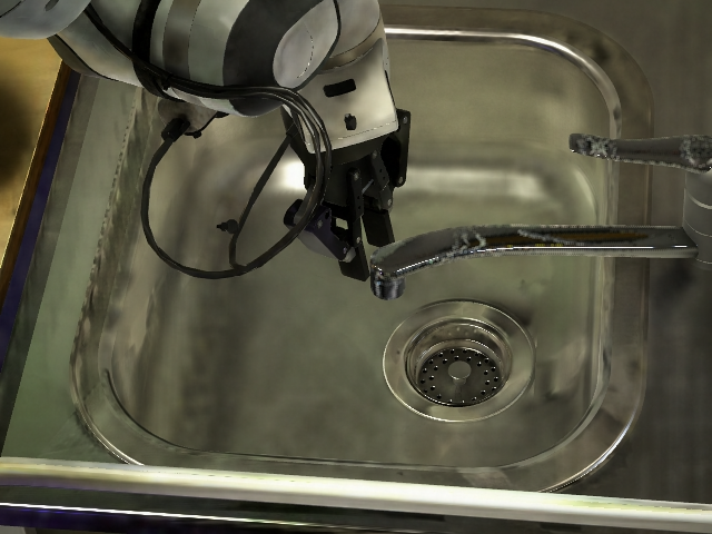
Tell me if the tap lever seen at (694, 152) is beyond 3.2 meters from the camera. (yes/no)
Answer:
no
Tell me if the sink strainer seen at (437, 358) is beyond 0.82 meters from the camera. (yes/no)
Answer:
yes
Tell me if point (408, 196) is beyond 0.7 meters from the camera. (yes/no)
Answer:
yes
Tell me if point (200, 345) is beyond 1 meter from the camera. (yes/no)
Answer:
yes
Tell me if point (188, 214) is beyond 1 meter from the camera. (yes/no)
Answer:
yes
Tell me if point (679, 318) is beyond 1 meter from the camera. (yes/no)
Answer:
yes
